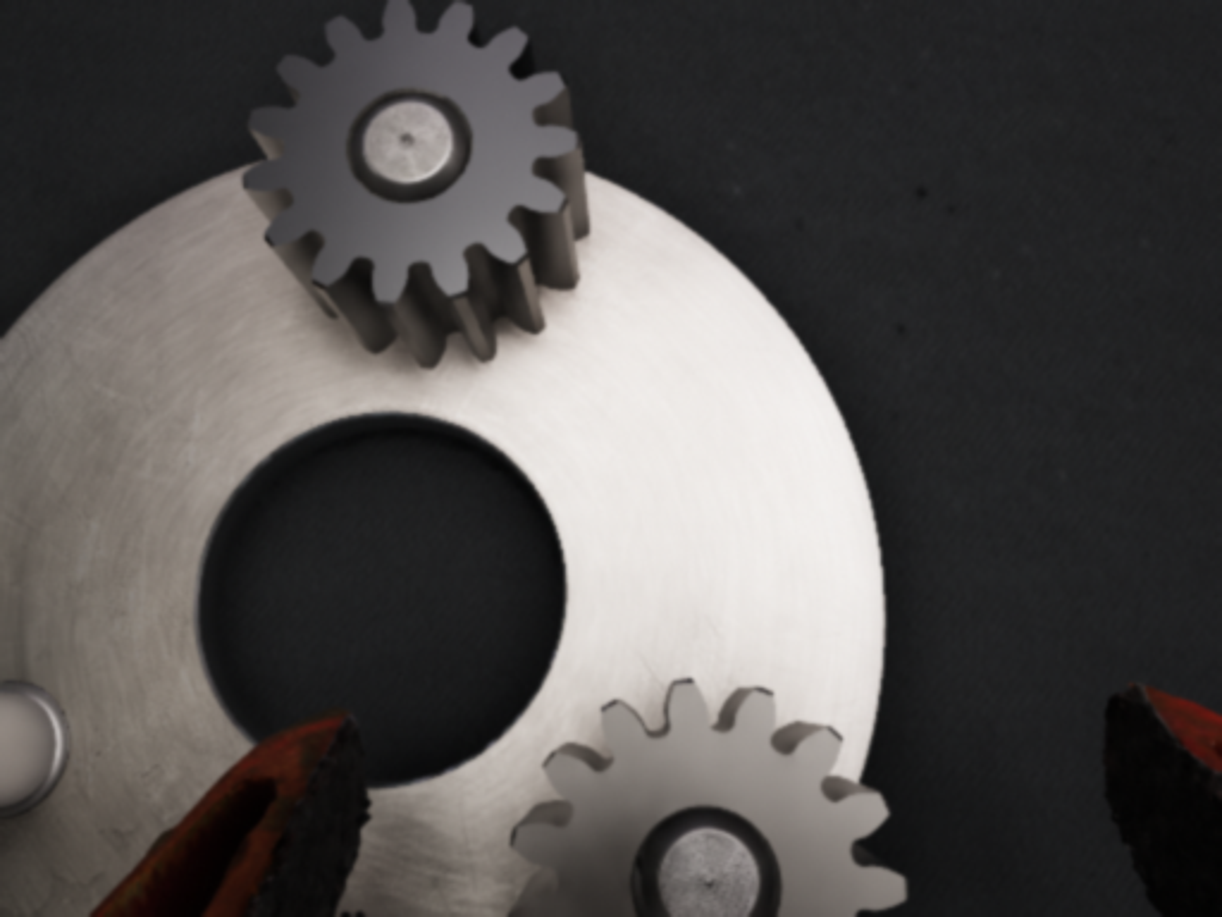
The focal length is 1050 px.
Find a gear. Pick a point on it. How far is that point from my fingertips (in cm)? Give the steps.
Where the fingertips would meet: at (727, 791), depth ≈ 9.7 cm
Gear: at (321, 204), depth ≈ 12.8 cm
Forward = object depth − fingertip depth = 12.8 − 9.7 = 3.1 cm
Right of the fingertips ≈ -4.6 cm
Down from the fingertips ≈ -6.2 cm
Distance = √(forward² + right² + down²) = √(3.1² + (-4.6)² + (-6.2)²) = 8.3 cm
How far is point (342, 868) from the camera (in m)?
0.088
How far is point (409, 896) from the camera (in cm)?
13.4
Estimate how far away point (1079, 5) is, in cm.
16.9
